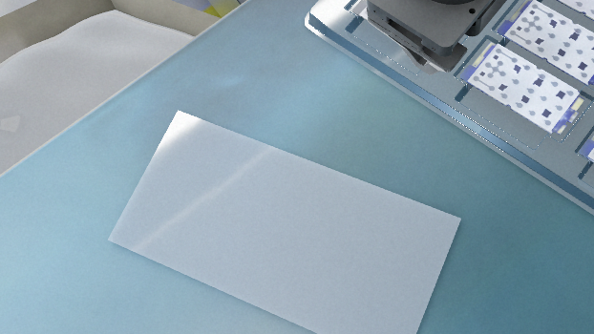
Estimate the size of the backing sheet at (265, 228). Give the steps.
Physical size ~ 25.5 cm
Edges: (140, 178), (431, 294)
Size in the image = sqrt((431 - 140)**2 + (294 - 178)**2) = 313 px
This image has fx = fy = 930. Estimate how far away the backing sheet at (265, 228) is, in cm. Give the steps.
Distance = focal length * physical size / size in the image = 930 * 25.5 / 313 = 75.8 cm
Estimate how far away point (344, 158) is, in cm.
76.6
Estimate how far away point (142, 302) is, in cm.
73.4
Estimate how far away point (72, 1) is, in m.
1.242
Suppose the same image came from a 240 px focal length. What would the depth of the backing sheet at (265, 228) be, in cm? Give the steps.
Distance = focal length * physical size / size in the image = 240 * 25.5 / 313 = 19.6 cm
